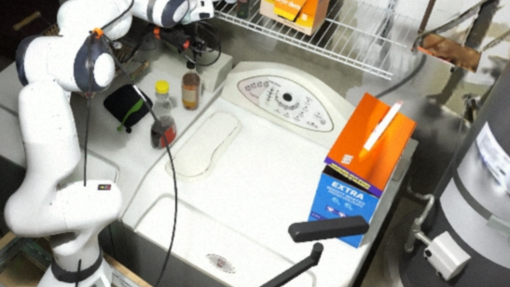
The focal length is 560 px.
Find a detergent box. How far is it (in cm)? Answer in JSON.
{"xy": [374, 128], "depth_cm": 152.7}
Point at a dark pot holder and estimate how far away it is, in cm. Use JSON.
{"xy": [117, 102], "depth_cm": 190.1}
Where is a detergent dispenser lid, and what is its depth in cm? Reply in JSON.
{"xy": [203, 139], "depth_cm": 182.0}
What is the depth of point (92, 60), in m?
1.118
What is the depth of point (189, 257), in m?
1.639
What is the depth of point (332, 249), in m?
1.607
